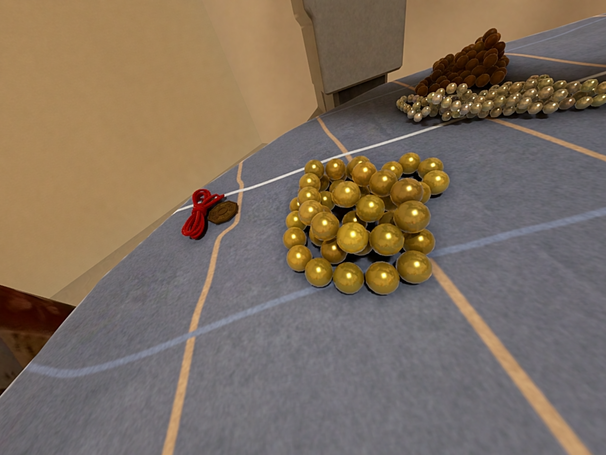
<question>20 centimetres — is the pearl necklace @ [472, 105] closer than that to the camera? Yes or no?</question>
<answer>yes</answer>
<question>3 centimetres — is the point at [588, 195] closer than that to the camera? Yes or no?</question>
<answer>no</answer>
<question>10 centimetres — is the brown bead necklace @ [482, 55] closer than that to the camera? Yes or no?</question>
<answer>no</answer>
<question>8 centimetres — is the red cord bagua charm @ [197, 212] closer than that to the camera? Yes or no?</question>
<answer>no</answer>
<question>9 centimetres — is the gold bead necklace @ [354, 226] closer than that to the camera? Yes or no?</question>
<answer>yes</answer>
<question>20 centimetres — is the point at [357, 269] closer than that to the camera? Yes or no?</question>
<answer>yes</answer>
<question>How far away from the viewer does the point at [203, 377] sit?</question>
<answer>Approximately 6.8 centimetres.</answer>
